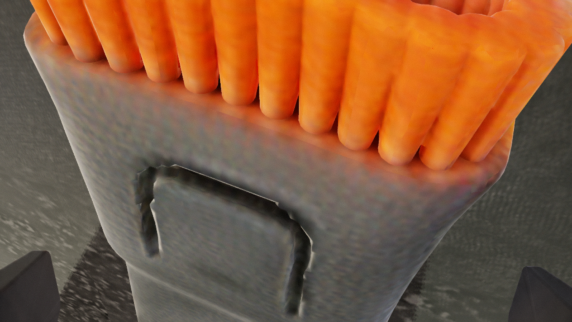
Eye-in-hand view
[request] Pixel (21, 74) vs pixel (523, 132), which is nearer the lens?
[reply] pixel (523, 132)
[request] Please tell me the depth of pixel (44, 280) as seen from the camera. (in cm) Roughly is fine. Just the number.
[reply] 11
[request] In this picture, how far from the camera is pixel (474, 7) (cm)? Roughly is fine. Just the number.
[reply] 6
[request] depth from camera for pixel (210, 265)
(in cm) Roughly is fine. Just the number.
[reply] 8
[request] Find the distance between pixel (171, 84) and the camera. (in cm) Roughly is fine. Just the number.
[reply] 6
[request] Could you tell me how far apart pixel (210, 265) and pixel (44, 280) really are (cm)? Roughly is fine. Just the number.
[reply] 5
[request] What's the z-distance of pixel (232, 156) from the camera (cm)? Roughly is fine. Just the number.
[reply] 6
